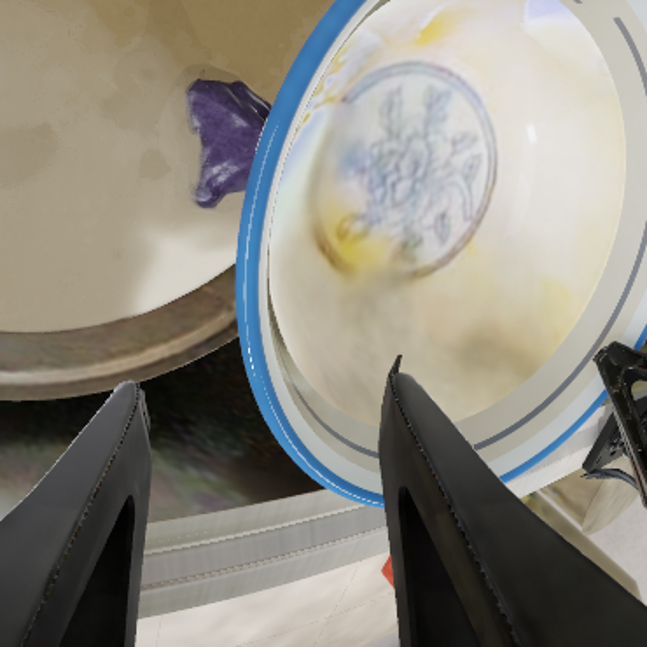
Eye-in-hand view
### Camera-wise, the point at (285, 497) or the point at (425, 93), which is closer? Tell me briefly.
The point at (425, 93).

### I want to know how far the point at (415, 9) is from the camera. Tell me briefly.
About 175 mm.

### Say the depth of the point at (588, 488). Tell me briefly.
Looks like 1265 mm.

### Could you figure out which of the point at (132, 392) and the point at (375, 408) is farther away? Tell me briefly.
The point at (375, 408) is the more distant one.

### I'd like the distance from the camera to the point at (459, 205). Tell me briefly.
Estimated at 250 mm.

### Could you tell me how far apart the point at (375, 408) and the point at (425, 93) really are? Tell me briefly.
I get 129 mm.

